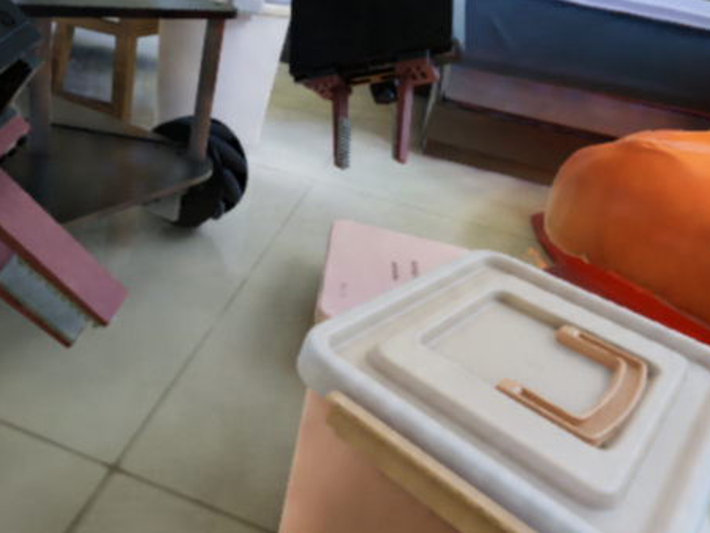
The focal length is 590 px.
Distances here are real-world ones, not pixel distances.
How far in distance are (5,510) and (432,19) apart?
48.2 centimetres

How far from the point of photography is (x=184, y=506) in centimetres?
41.3

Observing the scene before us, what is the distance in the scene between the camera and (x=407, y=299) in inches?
16.25

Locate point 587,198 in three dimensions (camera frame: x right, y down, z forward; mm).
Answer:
(324, -100, 987)

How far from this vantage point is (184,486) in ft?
1.408

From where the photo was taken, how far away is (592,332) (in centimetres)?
43.8

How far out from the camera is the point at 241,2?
1.006 m

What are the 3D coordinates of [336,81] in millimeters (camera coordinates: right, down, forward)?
(-25, -157, 513)

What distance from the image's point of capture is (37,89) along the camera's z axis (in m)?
0.538

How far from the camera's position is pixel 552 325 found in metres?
0.449

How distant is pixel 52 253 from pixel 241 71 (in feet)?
3.213

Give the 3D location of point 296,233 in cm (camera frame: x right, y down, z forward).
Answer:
(-10.4, -5.0, 90.6)

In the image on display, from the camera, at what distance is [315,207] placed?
1.022m

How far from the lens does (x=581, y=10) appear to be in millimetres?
1247
